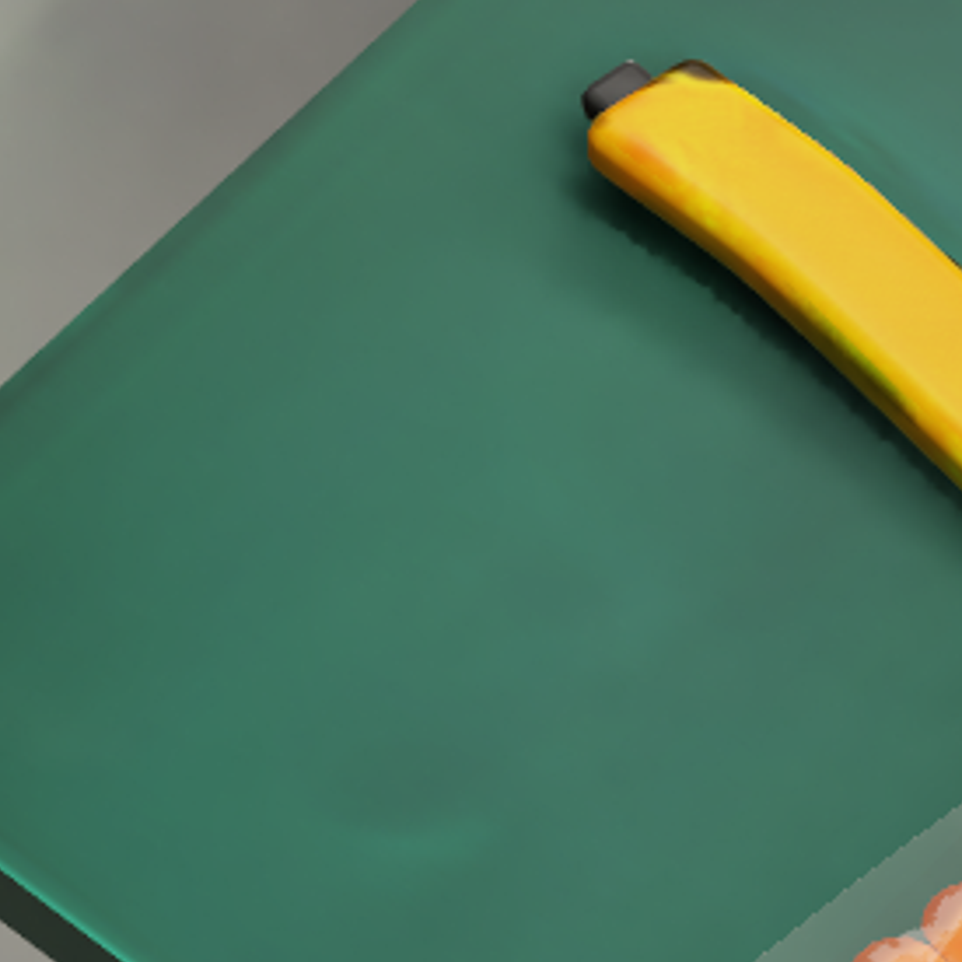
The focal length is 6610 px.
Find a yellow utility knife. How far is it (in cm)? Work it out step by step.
Location: (932, 337)
Opposite edges: (855, 384), (960, 266)
Span in pixels = √((960 - 855)² + (384 - 266)²) = 158 px
Actual span ≈ 3.0 cm
Depth = focal length × actual span / span in pixels = 6610 × 3.0 / 158 = 125.5 cm
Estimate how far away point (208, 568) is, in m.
1.202
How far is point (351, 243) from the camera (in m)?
1.246
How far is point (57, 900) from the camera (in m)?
1.161
